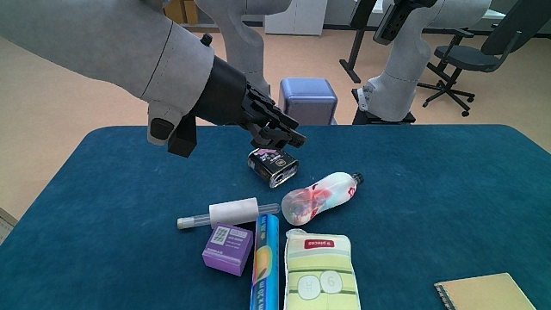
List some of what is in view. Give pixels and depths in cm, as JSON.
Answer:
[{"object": "purple box", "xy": [233, 254], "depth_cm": 40.3}, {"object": "black tin box", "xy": [280, 169], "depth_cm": 55.0}, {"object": "clear cylinder", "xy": [197, 220], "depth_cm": 46.9}, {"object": "blue food wrap box", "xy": [268, 244], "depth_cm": 42.0}, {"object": "plastic bottle", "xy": [320, 201], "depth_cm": 48.6}, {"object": "paper tube", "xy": [244, 214], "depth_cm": 46.9}]

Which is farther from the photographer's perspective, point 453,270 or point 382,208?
point 382,208

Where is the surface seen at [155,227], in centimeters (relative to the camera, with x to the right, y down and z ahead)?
(-24.4, 14.8, 47.7)

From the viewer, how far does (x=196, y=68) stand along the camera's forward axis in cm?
23.2

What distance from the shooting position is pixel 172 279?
1.347 ft

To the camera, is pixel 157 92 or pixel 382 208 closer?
pixel 157 92

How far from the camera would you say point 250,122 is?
28.6 cm

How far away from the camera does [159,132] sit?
27.3 cm

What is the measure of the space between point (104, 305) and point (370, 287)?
1.470 feet

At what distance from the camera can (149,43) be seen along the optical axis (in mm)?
208

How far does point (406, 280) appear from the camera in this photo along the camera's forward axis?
17.12 inches

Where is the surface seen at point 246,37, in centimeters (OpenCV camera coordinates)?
(-7.6, -31.0, 61.9)

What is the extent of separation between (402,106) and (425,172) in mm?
246

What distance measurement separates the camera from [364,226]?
511 mm

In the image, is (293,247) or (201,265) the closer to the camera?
(293,247)

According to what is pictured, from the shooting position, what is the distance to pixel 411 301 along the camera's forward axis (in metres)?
0.409

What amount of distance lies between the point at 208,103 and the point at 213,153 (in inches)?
15.72

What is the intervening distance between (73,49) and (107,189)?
1.457ft
